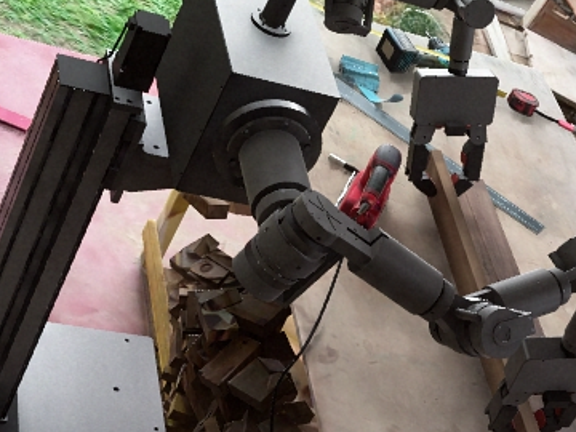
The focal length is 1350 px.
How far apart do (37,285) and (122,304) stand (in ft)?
4.17

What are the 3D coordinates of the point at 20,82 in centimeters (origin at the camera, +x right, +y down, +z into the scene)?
(-81.2, -40.5, 412.3)

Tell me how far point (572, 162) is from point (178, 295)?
42.01 inches

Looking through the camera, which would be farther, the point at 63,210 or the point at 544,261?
the point at 544,261

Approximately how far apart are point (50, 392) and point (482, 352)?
1.10m

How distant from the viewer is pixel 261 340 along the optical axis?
2.99m

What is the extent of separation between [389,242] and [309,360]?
2.103ft

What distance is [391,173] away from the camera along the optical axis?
280.3 cm

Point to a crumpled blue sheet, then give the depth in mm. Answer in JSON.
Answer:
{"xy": [354, 71], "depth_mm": 3286}

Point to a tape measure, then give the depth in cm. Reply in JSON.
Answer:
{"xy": [527, 101], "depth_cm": 350.1}

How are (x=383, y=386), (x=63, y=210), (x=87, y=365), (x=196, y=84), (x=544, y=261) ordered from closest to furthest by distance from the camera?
(x=196, y=84) → (x=63, y=210) → (x=383, y=386) → (x=87, y=365) → (x=544, y=261)

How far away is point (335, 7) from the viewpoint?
2591 millimetres

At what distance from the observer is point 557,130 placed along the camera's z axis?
11.607 ft

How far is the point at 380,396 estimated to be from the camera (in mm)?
2479

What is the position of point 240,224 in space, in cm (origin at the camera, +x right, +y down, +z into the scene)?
(-14.1, 2.6, 404.7)

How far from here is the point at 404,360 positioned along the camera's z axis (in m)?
2.58

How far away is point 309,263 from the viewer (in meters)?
1.85

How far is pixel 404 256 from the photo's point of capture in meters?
1.89

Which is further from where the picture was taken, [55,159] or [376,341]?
[376,341]
